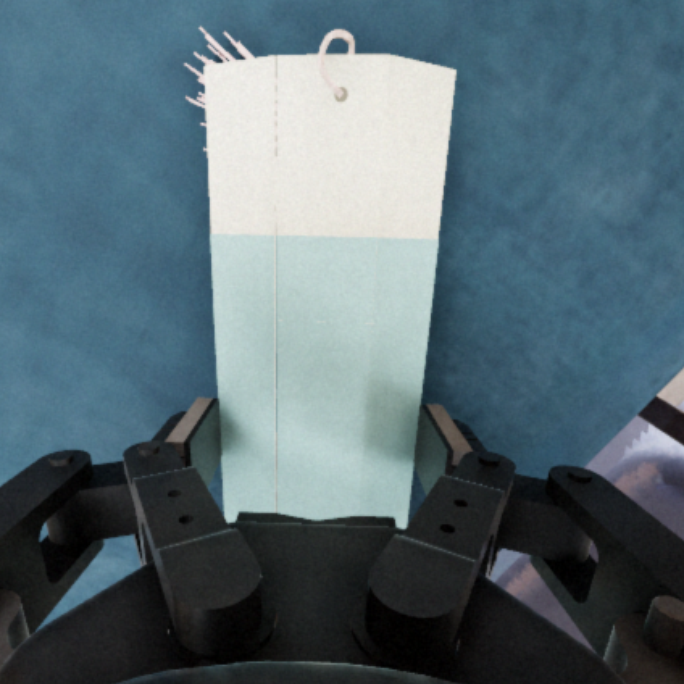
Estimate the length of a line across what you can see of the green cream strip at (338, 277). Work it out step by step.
Physical size: about 6.5 cm
Opposite edges: (211, 273), (433, 281)
Apparent size = sqrt((433 - 211)^2 + (281 - 273)^2) = 222 px
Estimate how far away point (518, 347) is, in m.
0.180
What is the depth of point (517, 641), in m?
0.064
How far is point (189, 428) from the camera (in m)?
0.129
